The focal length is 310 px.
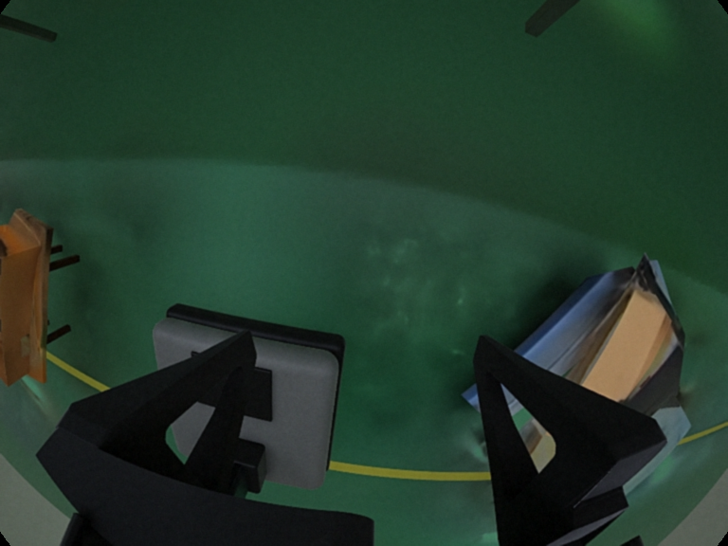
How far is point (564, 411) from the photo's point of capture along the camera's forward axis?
5.4 cm

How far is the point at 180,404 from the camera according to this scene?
65mm

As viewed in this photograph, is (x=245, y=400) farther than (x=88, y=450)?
Yes

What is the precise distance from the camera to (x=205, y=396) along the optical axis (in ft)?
2.071

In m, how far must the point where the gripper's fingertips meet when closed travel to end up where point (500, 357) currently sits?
0.051

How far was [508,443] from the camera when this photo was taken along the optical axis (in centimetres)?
8.6

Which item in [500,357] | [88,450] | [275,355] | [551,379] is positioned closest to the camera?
[88,450]

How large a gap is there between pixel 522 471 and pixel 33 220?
103.9cm

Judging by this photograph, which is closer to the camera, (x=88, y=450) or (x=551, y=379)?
(x=88, y=450)

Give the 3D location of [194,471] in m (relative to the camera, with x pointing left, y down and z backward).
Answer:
(0.058, 0.068, -0.079)

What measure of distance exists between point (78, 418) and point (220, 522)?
41 mm

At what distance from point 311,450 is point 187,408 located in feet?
2.384

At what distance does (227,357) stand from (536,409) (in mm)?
95

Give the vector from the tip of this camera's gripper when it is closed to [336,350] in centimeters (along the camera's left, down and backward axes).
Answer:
(6.2, 14.8, -57.2)

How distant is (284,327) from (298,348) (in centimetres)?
9.1

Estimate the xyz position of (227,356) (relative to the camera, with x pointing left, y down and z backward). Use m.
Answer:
(0.045, 0.028, -0.093)

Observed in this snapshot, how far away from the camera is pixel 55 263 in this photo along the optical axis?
65.6 cm

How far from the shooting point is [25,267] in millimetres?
457

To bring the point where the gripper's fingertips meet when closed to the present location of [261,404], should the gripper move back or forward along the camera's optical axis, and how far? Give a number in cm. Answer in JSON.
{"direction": "forward", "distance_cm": 51.0}

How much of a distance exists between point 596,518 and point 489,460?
5.2 centimetres

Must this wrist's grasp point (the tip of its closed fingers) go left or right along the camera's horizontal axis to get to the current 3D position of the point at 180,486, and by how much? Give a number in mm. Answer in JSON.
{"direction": "left", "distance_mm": 29}

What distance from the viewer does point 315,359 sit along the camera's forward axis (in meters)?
0.622

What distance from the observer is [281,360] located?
0.613 metres

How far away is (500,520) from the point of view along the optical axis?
72 millimetres

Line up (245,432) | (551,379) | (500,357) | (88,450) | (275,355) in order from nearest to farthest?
(88,450), (551,379), (500,357), (275,355), (245,432)

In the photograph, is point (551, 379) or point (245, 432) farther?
point (245, 432)

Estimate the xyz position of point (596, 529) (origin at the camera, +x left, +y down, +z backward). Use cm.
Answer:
(-6.5, 7.1, -4.6)
